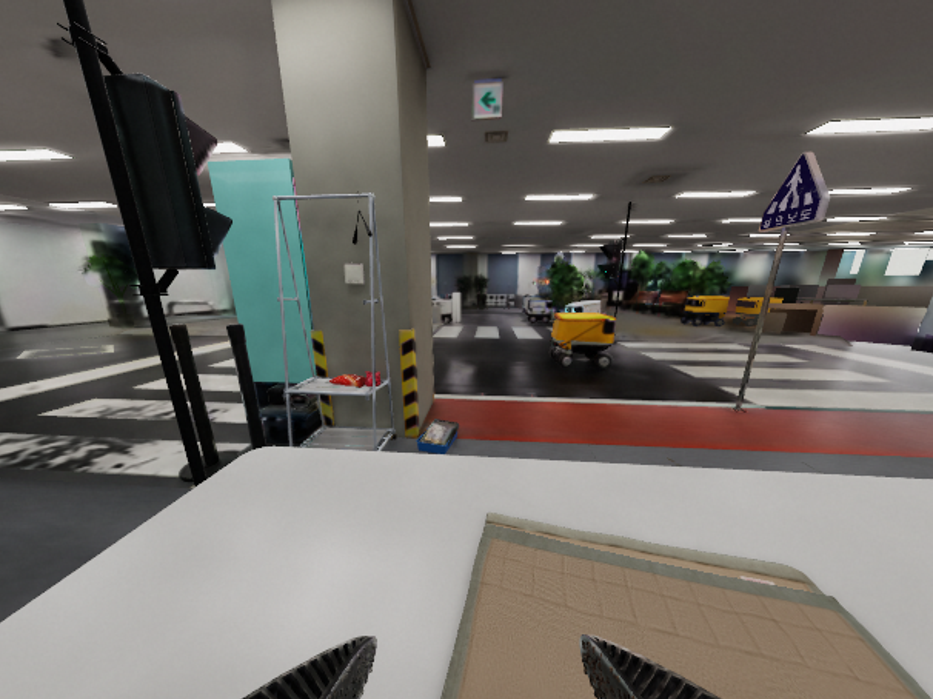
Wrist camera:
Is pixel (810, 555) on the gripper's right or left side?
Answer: Right.
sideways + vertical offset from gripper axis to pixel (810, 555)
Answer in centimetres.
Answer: 37.8 cm to the right, then 7.6 cm down.
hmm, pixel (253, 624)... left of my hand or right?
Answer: Left.
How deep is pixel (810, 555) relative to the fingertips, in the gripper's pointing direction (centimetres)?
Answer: 21.8 cm.
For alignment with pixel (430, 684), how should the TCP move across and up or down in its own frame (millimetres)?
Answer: 30 mm to the left, then 117 mm down.
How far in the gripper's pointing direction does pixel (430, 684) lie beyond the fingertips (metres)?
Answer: 0.112 m.
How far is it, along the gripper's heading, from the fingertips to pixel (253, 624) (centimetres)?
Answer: 15.0 cm.
